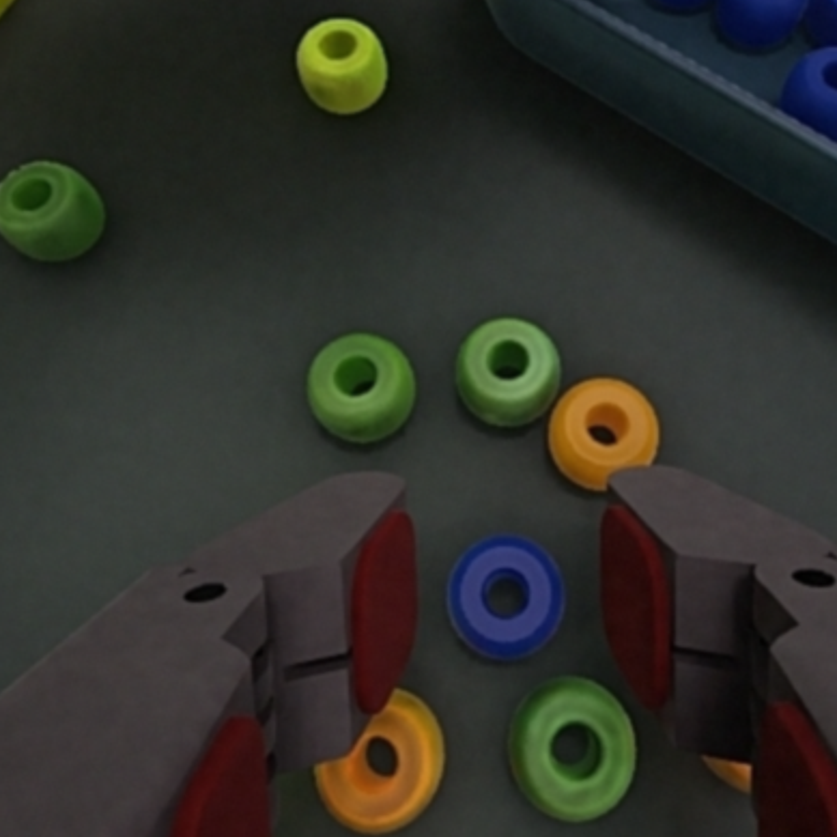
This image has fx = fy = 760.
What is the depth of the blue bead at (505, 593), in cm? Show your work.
True size ≈ 2.7 cm
Opposite edges: (505, 536), (505, 657)
Size in the image = 657 − 536 = 121 px
Distance from the camera = focal length × true size ÷ size in the image = 760 × 2.7 ÷ 121 = 17.0 cm
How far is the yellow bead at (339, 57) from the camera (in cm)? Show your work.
True size ≈ 3.0 cm
Opposite edges: (330, 19), (353, 111)
Size in the image = √((353 − 330)² + (111 − 19)²) = 95 px
Distance from the camera = focal length × true size ÷ size in the image = 760 × 3.0 ÷ 95 = 24.0 cm
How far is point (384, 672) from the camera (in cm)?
13.4
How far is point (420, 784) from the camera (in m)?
0.162
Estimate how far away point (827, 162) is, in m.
0.184
